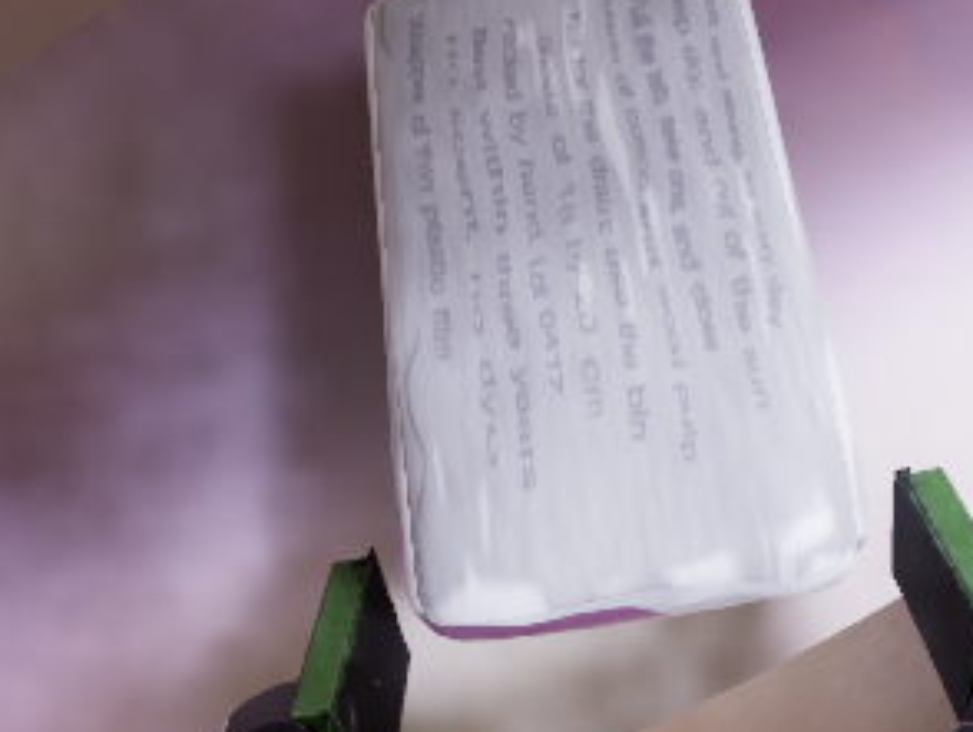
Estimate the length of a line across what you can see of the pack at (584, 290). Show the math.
Physical span ≈ 5.8 cm
Edges: (384, 323), (810, 253)
Apparent span = √((810 - 384)² + (323 - 253)²) = 432 px
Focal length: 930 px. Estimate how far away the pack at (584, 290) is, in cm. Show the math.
Depth = focal length · physical span / apparent span = 930 · 5.8 / 432 = 12.5 cm
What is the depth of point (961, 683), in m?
0.114
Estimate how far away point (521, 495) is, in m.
0.113
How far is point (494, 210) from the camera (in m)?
0.126
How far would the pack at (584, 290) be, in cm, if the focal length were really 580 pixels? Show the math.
Depth = focal length · physical span / apparent span = 580 · 5.8 / 432 = 7.8 cm
